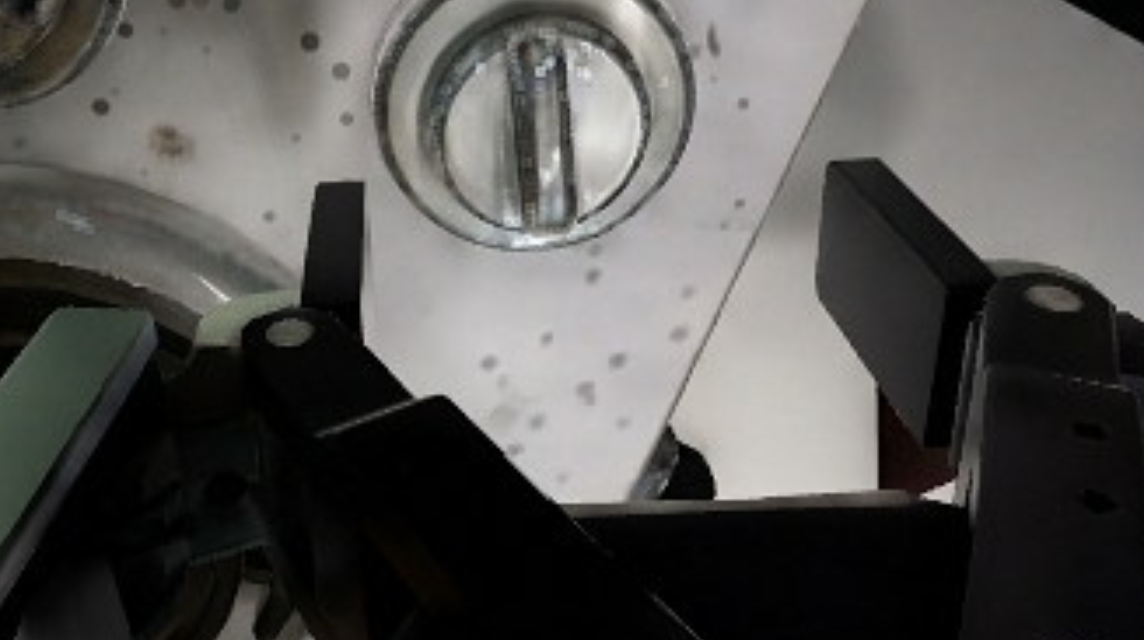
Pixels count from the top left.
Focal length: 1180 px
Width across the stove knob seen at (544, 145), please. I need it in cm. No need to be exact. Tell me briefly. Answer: Probably around 4 centimetres.
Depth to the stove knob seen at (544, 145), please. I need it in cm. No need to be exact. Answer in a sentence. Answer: I'd say 18 centimetres.
